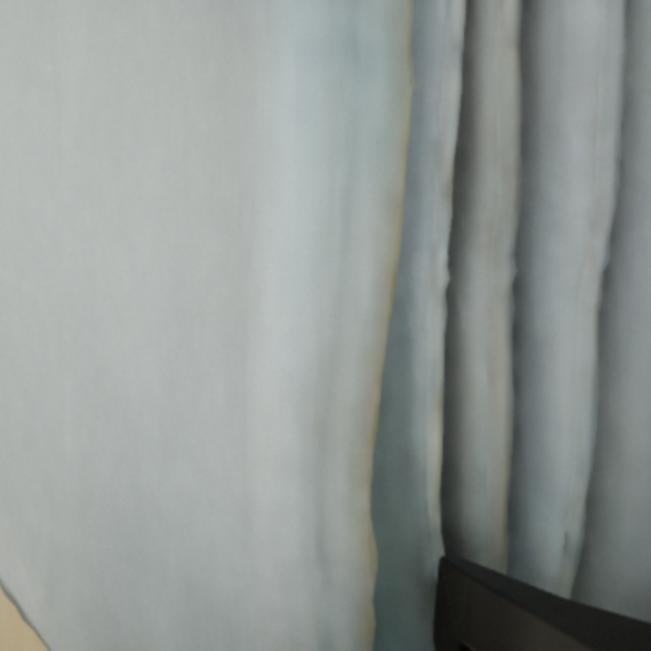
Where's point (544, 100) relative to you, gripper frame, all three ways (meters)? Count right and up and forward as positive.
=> +0.057, +0.071, +0.012
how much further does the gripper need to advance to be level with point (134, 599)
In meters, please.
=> 0.008
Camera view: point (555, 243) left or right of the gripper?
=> right
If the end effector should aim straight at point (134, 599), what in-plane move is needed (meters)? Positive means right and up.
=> +0.000, -0.005
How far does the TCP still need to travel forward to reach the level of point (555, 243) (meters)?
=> 0.007
